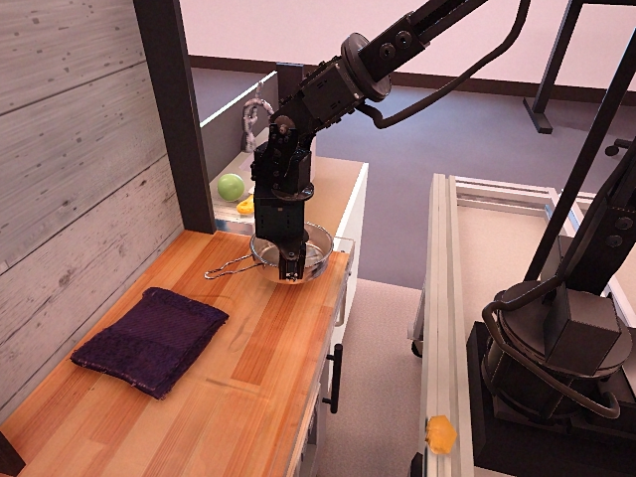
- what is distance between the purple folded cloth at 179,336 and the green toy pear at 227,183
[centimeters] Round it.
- roughly 24 cm
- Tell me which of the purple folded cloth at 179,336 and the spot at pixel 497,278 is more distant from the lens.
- the spot at pixel 497,278
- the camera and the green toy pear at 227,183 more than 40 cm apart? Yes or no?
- yes
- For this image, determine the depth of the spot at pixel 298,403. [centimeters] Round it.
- roughly 36 cm
